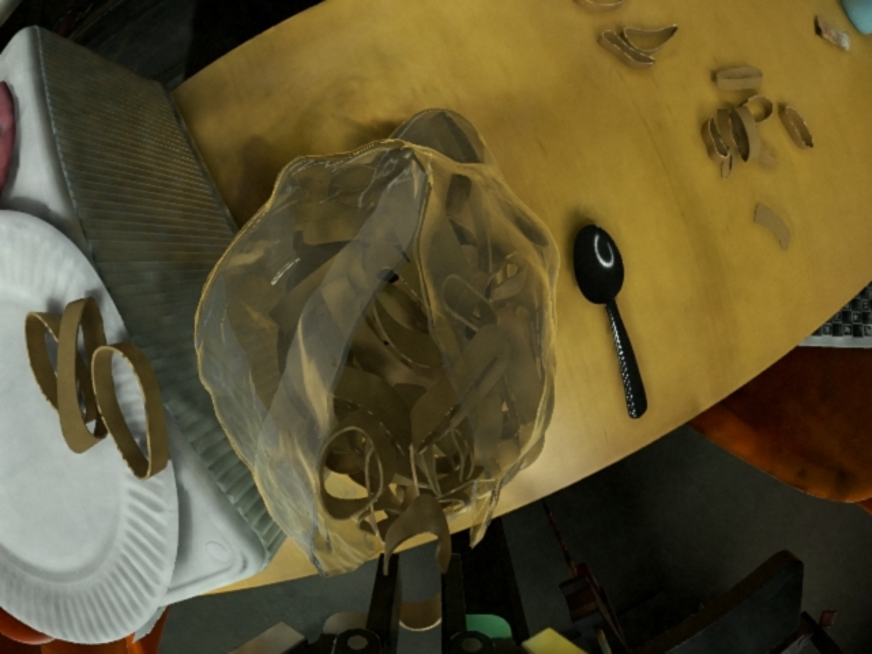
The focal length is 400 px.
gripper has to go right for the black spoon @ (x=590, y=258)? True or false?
true
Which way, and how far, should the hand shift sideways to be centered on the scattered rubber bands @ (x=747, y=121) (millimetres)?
right 268 mm
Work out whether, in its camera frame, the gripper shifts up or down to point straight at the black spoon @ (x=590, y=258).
up
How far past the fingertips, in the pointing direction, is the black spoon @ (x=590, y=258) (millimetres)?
around 168 mm
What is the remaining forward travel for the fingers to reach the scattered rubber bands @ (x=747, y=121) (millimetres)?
around 143 mm
